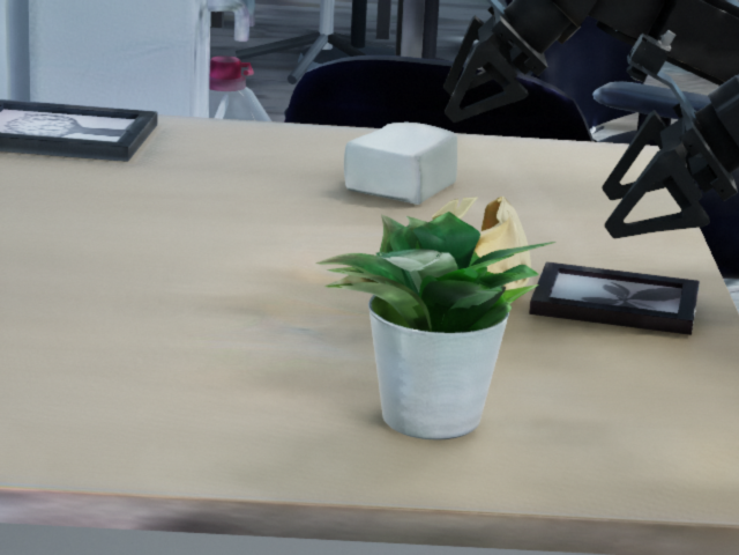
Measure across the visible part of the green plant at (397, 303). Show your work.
True size ≈ 13.5 cm
Edge pixels: (340, 279), (499, 346)
Apparent size = √((499 − 340)² + (346 − 279)²) = 173 px
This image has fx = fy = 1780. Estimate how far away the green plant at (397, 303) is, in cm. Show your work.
Distance from the camera = focal length × true size ÷ apparent size = 1780 × 13.5 ÷ 173 = 138.9 cm
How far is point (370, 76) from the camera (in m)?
2.449
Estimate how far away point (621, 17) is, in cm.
170.7
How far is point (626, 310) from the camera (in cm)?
165.8
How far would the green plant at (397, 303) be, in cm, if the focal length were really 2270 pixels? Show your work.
Distance from the camera = focal length × true size ÷ apparent size = 2270 × 13.5 ÷ 173 = 177.1 cm
